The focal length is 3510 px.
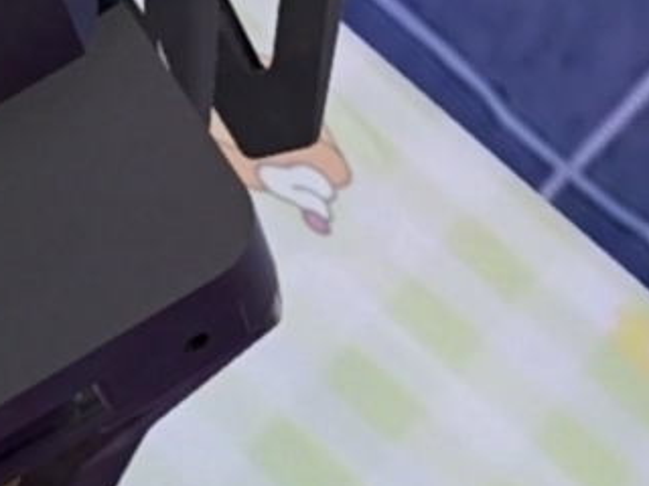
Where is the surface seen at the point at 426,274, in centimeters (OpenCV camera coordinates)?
(2.5, 0.8, 86.3)

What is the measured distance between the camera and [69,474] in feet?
1.194

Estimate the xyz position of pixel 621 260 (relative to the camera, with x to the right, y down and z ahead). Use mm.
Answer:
(80, 5, 951)

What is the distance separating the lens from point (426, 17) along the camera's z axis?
94.4 centimetres

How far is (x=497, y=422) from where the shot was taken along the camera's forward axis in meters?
0.832

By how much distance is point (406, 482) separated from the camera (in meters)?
0.787

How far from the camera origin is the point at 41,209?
0.297 m

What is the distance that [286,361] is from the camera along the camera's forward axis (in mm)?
792

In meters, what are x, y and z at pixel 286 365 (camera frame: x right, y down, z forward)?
(-0.008, 0.028, 0.791)

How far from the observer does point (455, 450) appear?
2.660 feet

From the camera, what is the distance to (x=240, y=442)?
756 millimetres

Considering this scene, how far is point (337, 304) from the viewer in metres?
0.825
